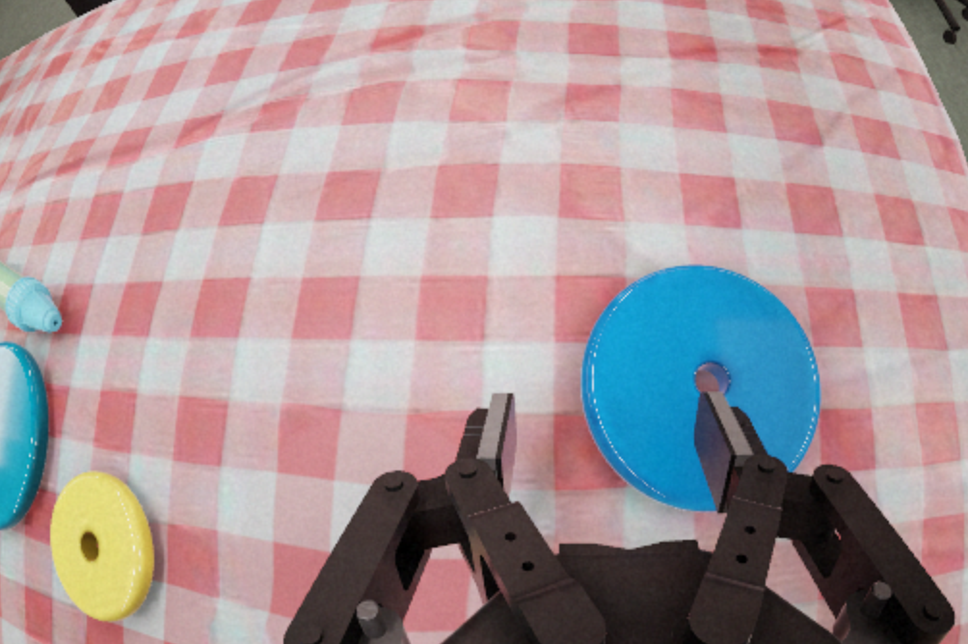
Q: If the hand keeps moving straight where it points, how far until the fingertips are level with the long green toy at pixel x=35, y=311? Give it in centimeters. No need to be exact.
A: ~3 cm
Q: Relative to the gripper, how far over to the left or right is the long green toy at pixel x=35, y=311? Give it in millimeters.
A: 311 mm left
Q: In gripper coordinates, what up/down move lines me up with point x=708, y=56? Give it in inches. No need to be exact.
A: 5 in up
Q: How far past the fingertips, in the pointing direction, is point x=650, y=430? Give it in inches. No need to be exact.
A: ~1 in
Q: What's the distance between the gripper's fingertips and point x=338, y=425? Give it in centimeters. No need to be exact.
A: ~12 cm
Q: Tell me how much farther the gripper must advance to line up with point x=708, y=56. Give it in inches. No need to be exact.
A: ~8 in
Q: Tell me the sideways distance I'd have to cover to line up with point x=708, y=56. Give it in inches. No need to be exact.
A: 3 in right
